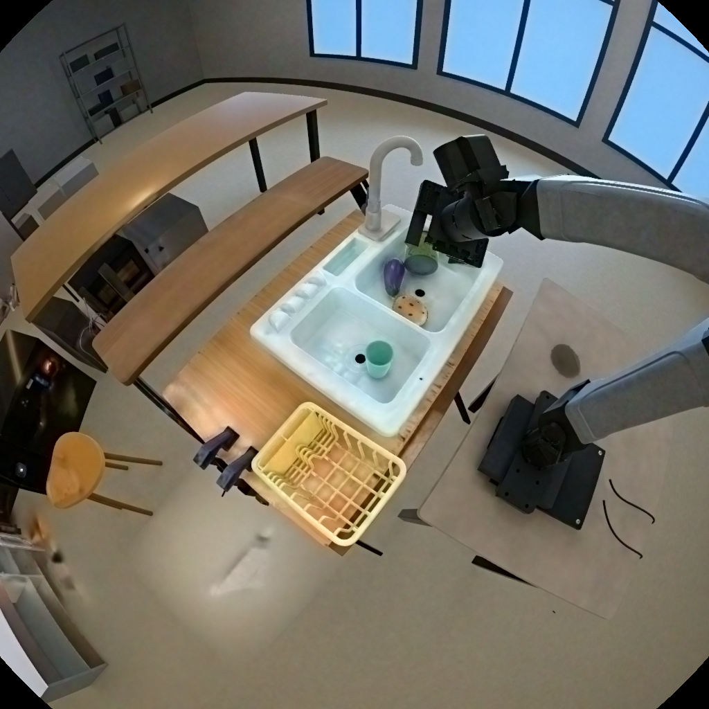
Of the two, the yellow dish rack at (282, 446) and point (467, 186), the one nearest the camera is point (467, 186).
The scene depth at the purple eggplant at (391, 286) is 0.54 m.
The distance from the camera to the mint green cup at (380, 353) is 0.48 m.
